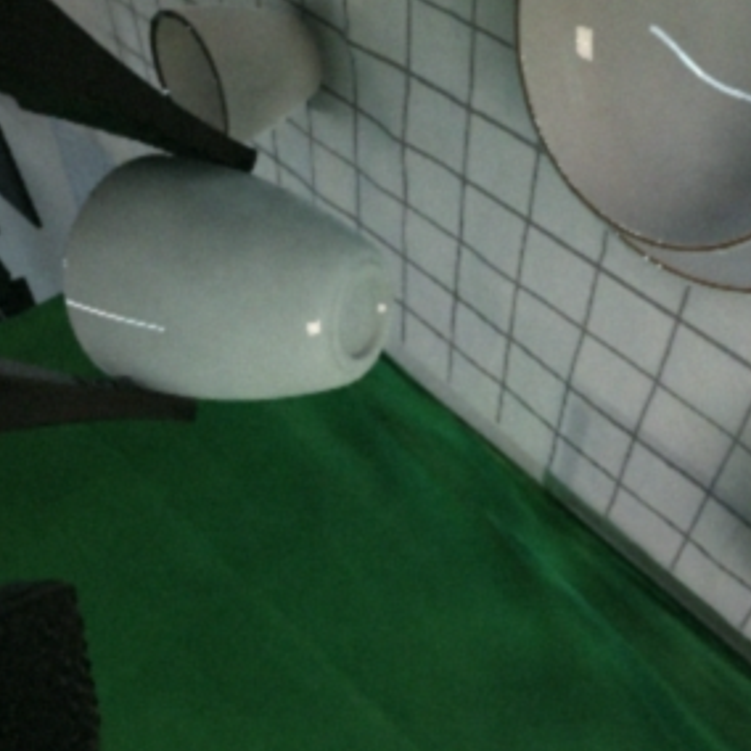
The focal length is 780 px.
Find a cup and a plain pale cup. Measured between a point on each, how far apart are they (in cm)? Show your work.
Cup: pixel (271, 62), depth ≈ 42.2 cm
Plain pale cup: pixel (271, 305), depth ≈ 20.6 cm
Difference in the image plane ≈ 17.0 cm
Depth difference = 42.2 - 20.6 = 21.6 cm
Straight-line distance = sqrt(difference in the image plane^2 + depth difference^2) = sqrt(17.0^2 + 21.6^2) = 27.5 cm
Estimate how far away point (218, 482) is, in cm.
51.0
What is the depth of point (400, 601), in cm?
46.0
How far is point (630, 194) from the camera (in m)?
0.29
